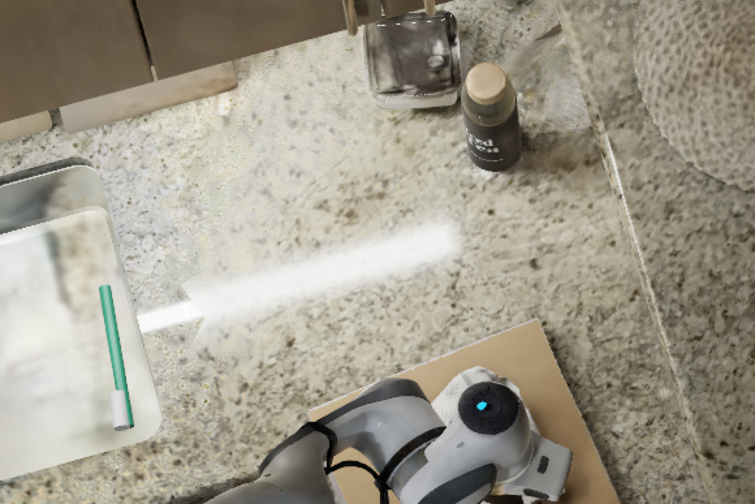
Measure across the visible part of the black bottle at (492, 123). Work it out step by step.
True span ≈ 7.0 cm
Opposite edges: (464, 128), (519, 120)
Span in the image = √((519 - 464)² + (128 - 120)²) = 56 px
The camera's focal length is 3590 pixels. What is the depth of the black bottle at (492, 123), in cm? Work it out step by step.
Depth = focal length × true span / span in the image = 3590 × 7.0 / 56 = 448.8 cm
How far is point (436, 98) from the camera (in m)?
4.67
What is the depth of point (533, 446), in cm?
424.1
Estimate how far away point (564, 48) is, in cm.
475.4
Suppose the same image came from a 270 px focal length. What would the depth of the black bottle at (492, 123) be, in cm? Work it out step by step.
Depth = focal length × true span / span in the image = 270 × 7.0 / 56 = 33.8 cm
